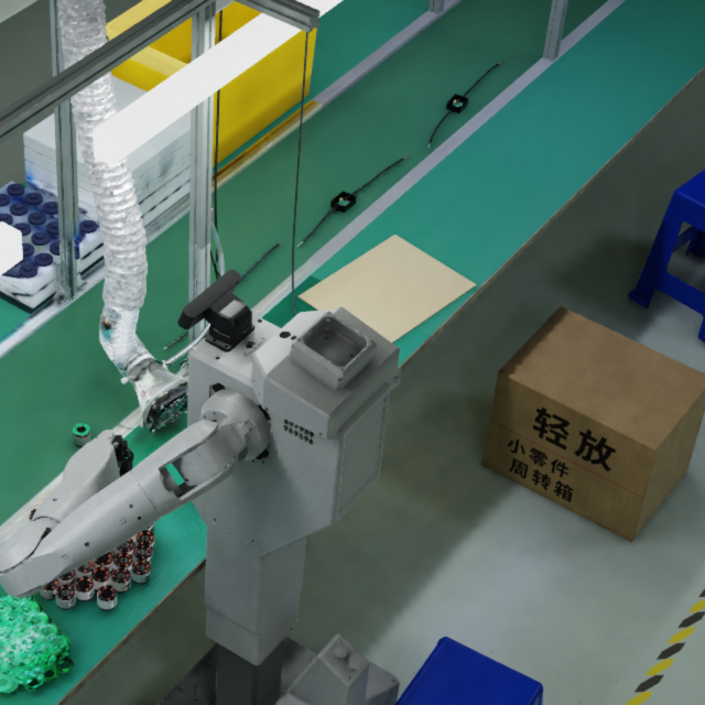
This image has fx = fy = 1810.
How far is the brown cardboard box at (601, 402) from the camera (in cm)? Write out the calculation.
Physical span ≈ 53.9 cm
Opposite edges: (554, 502), (631, 339)
Apparent span = √((631 − 554)² + (502 − 339)²) = 180 px
Distance from the camera = focal length × physical span / apparent span = 1810 × 53.9 / 180 = 542.0 cm
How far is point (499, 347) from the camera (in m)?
5.960
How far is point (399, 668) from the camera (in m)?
4.951
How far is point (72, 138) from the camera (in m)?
4.513
